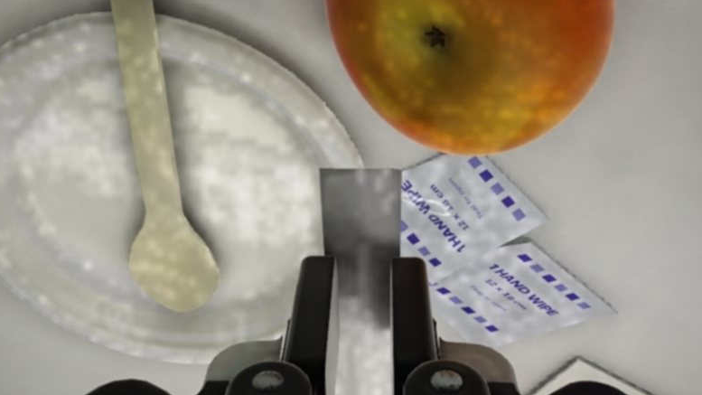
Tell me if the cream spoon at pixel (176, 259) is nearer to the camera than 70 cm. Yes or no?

Yes

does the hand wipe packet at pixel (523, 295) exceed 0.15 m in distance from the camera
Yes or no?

Yes

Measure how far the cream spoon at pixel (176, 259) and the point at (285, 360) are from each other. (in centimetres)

18.6 cm

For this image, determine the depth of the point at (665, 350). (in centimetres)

31.0 cm

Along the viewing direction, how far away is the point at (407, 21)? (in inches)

7.0 in

